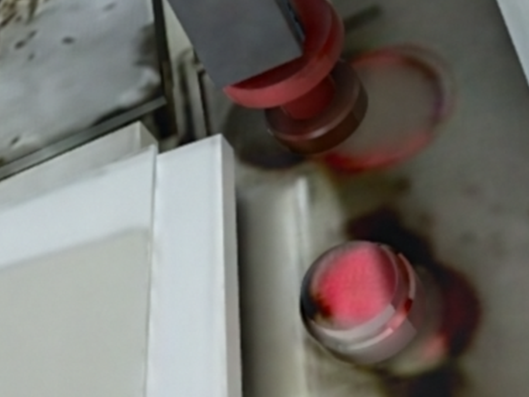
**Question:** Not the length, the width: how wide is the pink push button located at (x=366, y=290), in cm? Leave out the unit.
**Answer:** 2.4

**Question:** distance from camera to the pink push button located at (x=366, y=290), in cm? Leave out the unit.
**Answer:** 25.4

